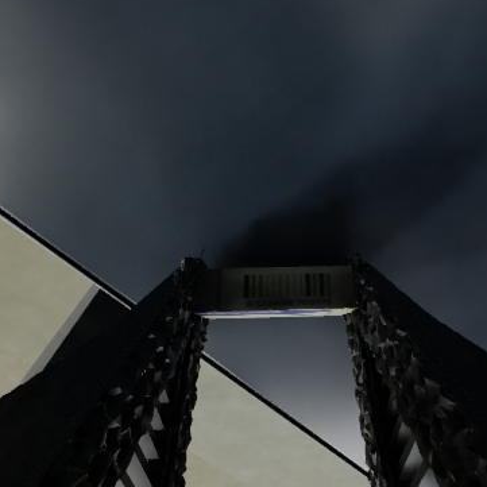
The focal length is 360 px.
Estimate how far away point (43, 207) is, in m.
0.094
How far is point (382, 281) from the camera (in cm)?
8.0
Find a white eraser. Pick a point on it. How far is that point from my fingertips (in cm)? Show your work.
Where the fingertips would meet: at (275, 274), depth ~ 10.0 cm
White eraser: at (263, 288), depth ~ 8.8 cm
Ahead = object depth - fingertip depth = 8.8 - 10.0 = -1.2 cm
Right of the fingertips ~ -0.2 cm
Down from the fingertips ~ 0.1 cm
Total distance = sqrt(ahead**2 + right**2 + down**2) = sqrt((-1.2)**2 + (-0.2)**2 + 0.1**2) = 1.2 cm
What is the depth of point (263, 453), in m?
1.615
